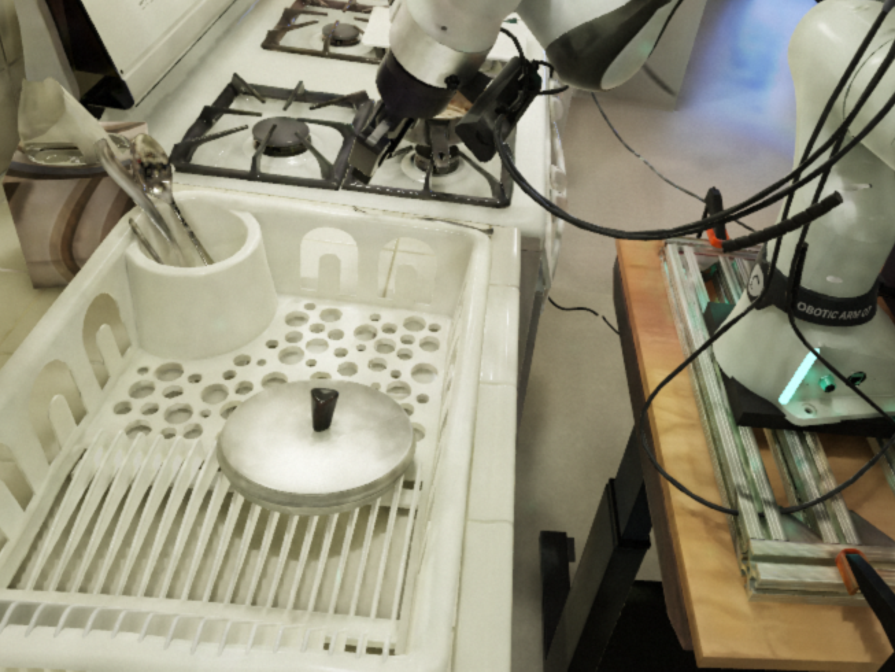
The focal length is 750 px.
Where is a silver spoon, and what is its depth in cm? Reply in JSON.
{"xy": [144, 147], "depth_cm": 71.5}
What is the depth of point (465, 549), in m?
0.62
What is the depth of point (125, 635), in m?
0.42
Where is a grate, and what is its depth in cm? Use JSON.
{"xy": [232, 91], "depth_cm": 116.7}
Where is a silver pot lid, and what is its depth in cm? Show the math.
Pixel: (278, 446)
Edge pixels: (216, 447), (416, 447)
Apparent size = 416 - 216 = 200 px
Real size ≈ 15.3 cm
Distance = focal length · real size / apparent size = 750 · 15.3 / 200 = 57.4 cm
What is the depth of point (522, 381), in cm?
119.1
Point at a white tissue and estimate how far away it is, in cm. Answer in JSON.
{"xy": [58, 124], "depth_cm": 69.5}
